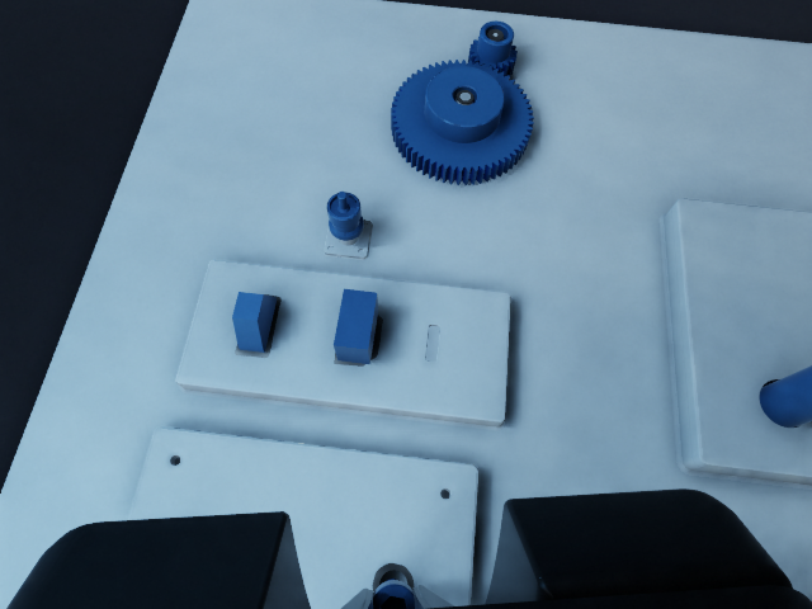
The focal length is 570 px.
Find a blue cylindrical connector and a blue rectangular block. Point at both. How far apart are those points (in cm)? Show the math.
Blue cylindrical connector: at (341, 221), depth ≈ 21.0 cm
Blue rectangular block: at (350, 317), depth ≈ 19.3 cm
Difference in the image plane ≈ 3.6 cm
Depth difference = 21.0 − 19.3 = 1.7 cm
Straight-line distance = √(difference in the image plane² + depth difference²) = √(3.6² + 1.7²) = 4.0 cm
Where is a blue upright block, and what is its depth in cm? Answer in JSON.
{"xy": [255, 324], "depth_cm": 19.3}
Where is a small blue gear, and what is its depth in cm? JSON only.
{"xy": [505, 56], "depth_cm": 25.9}
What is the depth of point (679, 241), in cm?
22.2
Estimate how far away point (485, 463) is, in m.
0.199
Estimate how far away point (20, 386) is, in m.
0.213
